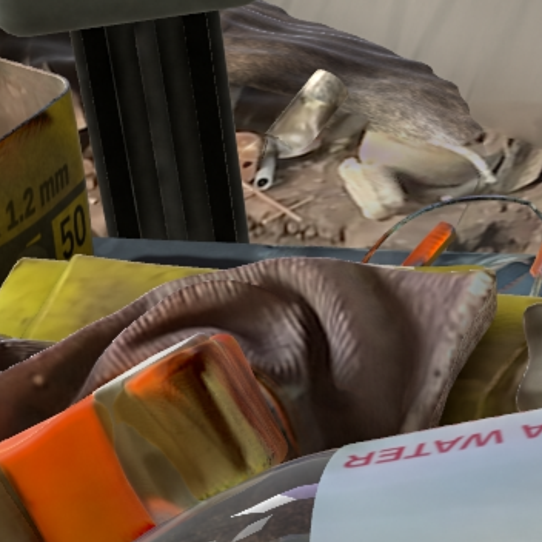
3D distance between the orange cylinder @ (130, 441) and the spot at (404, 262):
278 millimeters
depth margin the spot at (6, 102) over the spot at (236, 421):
306 millimeters
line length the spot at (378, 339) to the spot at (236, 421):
96 millimeters
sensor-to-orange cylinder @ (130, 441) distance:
430 millimeters
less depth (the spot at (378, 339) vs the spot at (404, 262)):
the spot at (378, 339)
